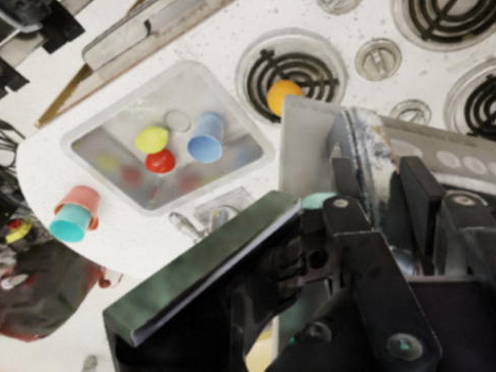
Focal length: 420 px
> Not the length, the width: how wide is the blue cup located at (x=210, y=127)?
approximately 4.3 cm
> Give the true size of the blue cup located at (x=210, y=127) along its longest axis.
approximately 7.4 cm
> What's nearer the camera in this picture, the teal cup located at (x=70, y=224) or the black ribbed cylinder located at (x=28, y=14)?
the black ribbed cylinder
